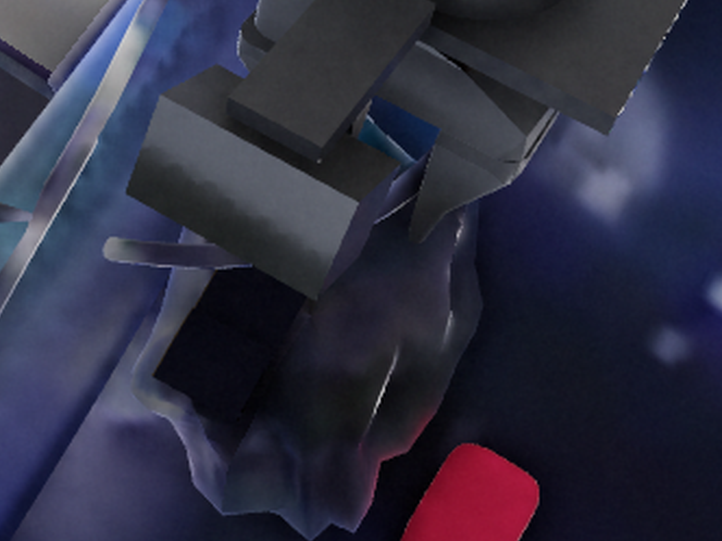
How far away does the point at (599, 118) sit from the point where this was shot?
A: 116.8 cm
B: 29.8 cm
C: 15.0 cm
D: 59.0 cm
B

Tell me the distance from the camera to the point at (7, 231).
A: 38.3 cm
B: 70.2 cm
A

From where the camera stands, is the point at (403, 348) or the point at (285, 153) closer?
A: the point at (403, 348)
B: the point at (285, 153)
B

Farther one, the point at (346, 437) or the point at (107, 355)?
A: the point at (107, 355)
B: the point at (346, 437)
A

